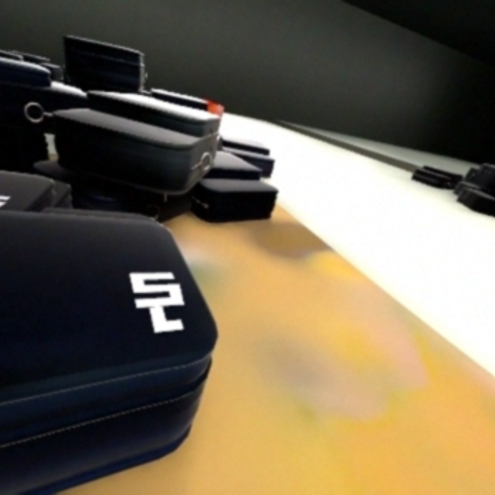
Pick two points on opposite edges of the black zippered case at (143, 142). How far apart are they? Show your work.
Actual size ≈ 15.9 cm
Opposite edges: (55, 120), (213, 160)
Apparent size = sqrt((213 - 55)^2 + (160 - 120)^2) = 163 px
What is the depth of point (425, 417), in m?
0.187
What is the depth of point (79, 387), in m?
0.093
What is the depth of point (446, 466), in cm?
16.1
